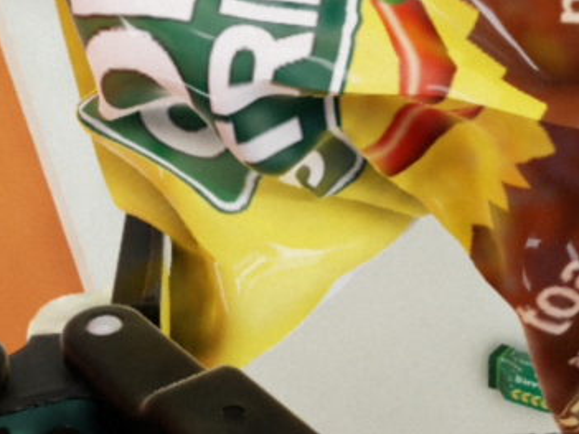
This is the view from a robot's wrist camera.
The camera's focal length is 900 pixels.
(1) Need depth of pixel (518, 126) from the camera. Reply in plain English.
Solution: The estimated depth of pixel (518, 126) from the camera is 101 millimetres.
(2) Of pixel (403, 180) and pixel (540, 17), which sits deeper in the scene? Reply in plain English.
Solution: Of pixel (403, 180) and pixel (540, 17), the more distant from the viewpoint is pixel (403, 180).
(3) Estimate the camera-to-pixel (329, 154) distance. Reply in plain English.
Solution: The distance from the camera to pixel (329, 154) is 128 millimetres.
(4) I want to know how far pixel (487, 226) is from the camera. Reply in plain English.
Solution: Seen from the camera, pixel (487, 226) lies at a depth of 124 millimetres.
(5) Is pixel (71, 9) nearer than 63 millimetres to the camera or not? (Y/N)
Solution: N
